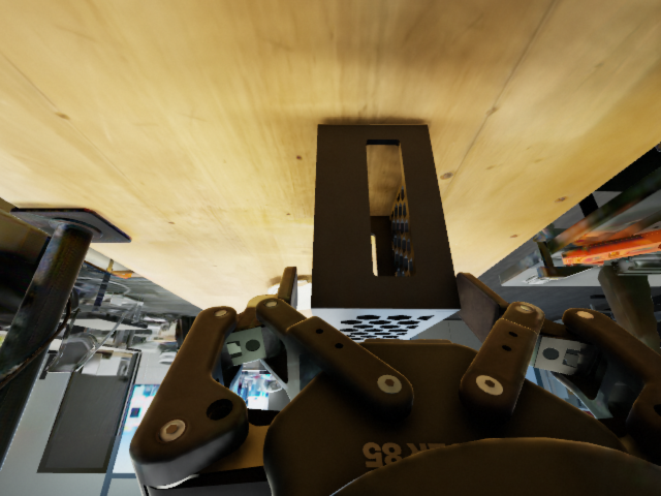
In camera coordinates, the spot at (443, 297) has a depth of fifteen centimetres.
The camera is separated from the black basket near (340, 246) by sixteen centimetres.
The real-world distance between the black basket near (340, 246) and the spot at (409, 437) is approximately eleven centimetres.
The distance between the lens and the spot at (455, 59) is seventeen centimetres.
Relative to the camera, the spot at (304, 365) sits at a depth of nine centimetres.
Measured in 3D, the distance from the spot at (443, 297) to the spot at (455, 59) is fourteen centimetres.
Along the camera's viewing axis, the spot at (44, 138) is twenty-two centimetres out.
